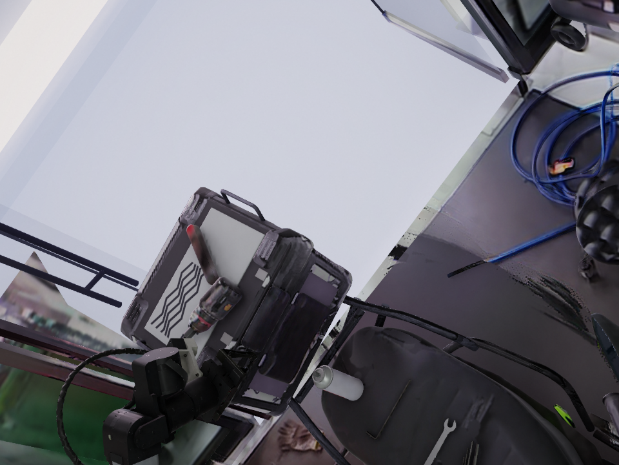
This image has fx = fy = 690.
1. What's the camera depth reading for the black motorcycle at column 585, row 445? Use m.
1.57
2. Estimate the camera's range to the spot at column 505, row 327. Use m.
2.35
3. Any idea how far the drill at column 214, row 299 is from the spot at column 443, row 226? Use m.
1.45
